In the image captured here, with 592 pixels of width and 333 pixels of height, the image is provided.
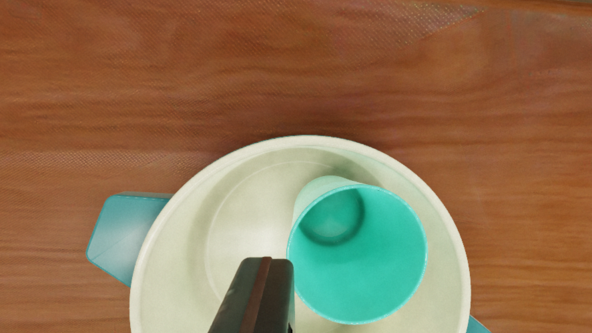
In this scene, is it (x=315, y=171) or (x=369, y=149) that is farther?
(x=315, y=171)

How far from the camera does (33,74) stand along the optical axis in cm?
15.3

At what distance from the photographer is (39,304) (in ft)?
0.533

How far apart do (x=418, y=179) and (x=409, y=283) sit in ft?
0.121

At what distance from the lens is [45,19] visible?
0.495ft

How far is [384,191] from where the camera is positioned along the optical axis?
9.6 centimetres

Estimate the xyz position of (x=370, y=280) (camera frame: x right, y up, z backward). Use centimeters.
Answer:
(3.0, -4.6, -12.0)

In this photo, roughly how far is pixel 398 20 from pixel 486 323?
0.185 metres

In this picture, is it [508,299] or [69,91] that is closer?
[69,91]

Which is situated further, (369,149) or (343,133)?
(343,133)

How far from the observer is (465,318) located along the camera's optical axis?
0.365 feet

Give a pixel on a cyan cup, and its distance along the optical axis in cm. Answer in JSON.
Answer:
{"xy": [338, 240], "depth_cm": 16.2}

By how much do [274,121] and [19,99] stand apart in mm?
128

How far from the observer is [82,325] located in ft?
0.540

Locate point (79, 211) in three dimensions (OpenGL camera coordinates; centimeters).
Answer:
(-11.3, -2.3, -15.9)

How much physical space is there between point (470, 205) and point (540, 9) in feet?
0.387

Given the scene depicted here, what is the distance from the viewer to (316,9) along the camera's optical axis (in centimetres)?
15.6

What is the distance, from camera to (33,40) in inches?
5.96
